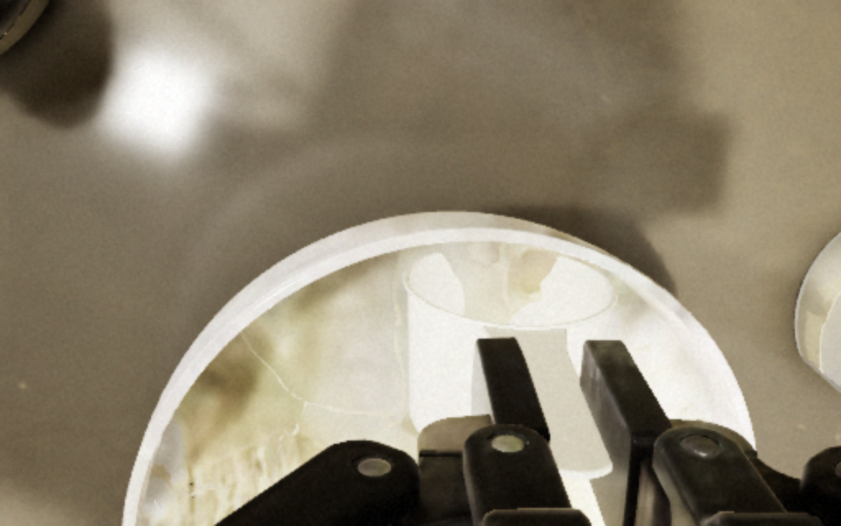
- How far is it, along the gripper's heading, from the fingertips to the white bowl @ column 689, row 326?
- Along where the gripper points, the separation between its tips and the white bowl @ column 689, row 326 is 5.4 centimeters.
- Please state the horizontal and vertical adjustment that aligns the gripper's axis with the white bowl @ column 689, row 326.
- The sideways and vertical offset from the gripper's axis to the white bowl @ column 689, row 326 is 4.4 centimeters to the right and 1.0 centimeters down.
